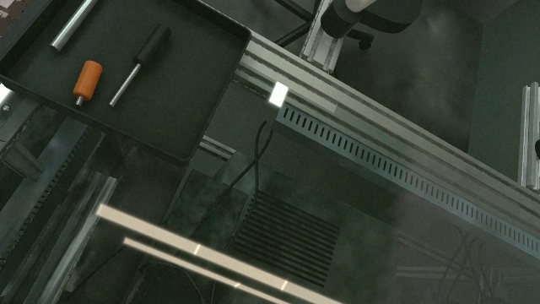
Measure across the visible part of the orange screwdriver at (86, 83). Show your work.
Actual span ≈ 5.8 cm
Edges: (77, 106), (95, 62)
Span in pixels = √((95 - 77)² + (106 - 62)²) = 48 px
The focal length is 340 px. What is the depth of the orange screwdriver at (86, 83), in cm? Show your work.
Depth = focal length × actual span / span in pixels = 340 × 5.8 / 48 = 41.1 cm
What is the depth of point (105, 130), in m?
0.409
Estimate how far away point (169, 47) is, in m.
0.478
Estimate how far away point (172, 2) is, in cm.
50.0
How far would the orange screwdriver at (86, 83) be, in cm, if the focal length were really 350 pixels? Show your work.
Depth = focal length × actual span / span in pixels = 350 × 5.8 / 48 = 42.3 cm
